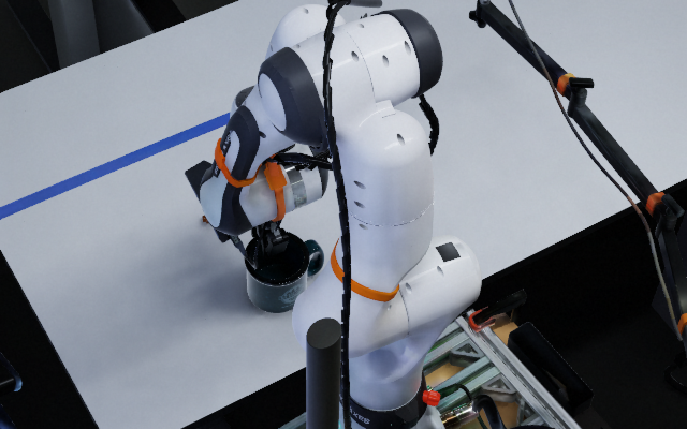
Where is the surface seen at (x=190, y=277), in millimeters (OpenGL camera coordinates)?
(-249, -102, -2331)

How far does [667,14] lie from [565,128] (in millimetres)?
363

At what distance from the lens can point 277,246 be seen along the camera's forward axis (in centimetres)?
217.2

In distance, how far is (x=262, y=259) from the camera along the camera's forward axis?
2311 millimetres

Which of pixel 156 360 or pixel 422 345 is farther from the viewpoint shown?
pixel 156 360

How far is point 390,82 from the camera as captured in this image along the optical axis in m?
1.604

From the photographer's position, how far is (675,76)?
262.9cm

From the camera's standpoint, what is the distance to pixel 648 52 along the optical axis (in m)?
2.664

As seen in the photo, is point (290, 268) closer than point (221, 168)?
No

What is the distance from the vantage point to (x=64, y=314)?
7.482ft

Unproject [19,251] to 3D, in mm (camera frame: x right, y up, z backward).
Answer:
(-531, -61, -2351)

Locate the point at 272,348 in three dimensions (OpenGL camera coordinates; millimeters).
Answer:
(-112, -210, -2256)

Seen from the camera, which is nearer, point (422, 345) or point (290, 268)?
point (422, 345)

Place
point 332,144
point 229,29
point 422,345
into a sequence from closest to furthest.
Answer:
point 332,144 < point 422,345 < point 229,29

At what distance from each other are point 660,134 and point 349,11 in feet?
2.044

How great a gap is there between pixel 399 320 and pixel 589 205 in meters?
0.774

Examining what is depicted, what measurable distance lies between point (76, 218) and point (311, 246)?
16.36 inches

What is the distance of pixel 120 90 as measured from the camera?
256.6 cm

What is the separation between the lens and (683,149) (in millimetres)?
2525

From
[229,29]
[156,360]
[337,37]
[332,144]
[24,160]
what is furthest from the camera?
[229,29]

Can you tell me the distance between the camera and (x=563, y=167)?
8.175ft

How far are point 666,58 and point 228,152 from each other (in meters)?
1.110

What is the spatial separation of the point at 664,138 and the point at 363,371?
91.5 cm
